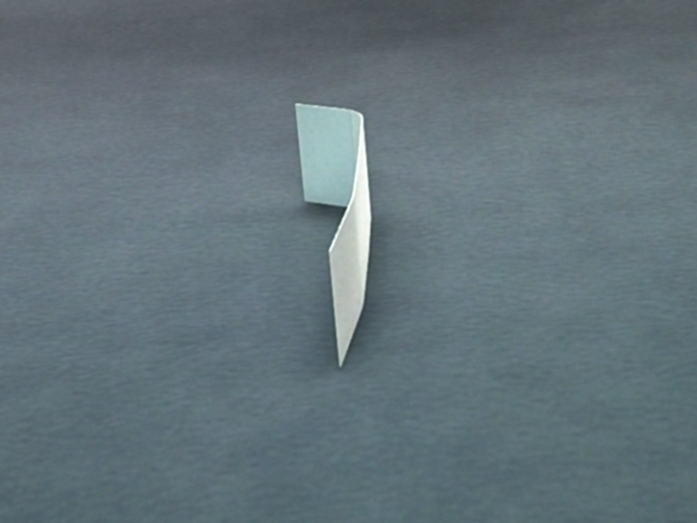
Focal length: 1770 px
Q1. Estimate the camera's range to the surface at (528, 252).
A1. It's roughly 281mm from the lens.

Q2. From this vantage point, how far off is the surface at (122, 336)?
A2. About 264mm from the camera.

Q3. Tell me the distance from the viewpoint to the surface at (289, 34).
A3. Roughly 406mm.

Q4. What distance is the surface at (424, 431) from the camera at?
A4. I'd estimate 230mm.

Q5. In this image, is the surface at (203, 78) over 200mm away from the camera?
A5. Yep

